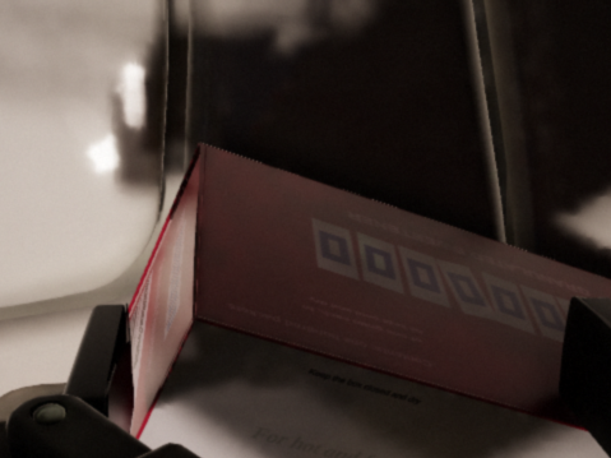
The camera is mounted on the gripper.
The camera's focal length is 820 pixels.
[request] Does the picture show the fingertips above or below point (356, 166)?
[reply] Below
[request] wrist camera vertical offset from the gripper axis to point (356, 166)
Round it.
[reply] 2 cm up
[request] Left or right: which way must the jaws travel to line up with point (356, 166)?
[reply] Right
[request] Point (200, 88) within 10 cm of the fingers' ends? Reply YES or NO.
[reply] YES
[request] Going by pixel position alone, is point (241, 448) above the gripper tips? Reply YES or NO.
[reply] NO
